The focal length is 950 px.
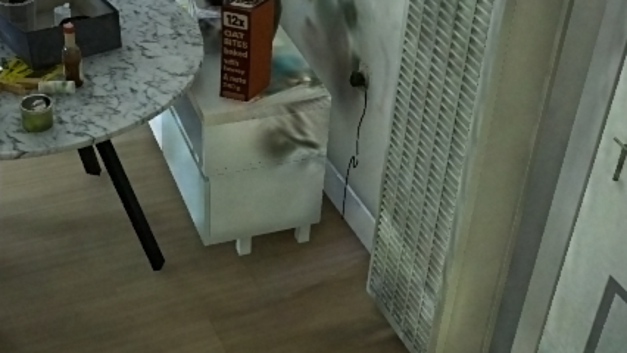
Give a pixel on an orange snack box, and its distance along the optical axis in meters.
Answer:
(246,62), 2.746 meters

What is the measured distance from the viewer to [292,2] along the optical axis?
342.6 centimetres

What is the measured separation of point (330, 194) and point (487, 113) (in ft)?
4.532

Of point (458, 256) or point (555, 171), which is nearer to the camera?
point (555, 171)

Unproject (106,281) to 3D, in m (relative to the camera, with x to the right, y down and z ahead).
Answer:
(-0.658, 0.335, 3.055)

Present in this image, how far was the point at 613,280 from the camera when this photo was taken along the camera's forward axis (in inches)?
82.50

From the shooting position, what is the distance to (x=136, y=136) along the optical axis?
3694 millimetres

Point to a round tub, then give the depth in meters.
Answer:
(37, 111), 2.366 meters

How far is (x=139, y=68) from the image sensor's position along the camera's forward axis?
8.784 ft

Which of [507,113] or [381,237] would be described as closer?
[507,113]

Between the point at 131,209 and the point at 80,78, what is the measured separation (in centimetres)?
54.9

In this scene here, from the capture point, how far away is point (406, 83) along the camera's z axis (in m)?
2.419

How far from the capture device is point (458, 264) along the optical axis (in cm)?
239.3

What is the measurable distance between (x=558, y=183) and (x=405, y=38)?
529 millimetres

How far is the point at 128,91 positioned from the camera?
8.459 feet

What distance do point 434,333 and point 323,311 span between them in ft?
1.786

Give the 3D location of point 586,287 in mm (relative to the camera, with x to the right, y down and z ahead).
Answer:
(637, 260, 2183)

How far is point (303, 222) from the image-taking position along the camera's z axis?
3162 millimetres

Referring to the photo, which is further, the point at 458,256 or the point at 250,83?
the point at 250,83
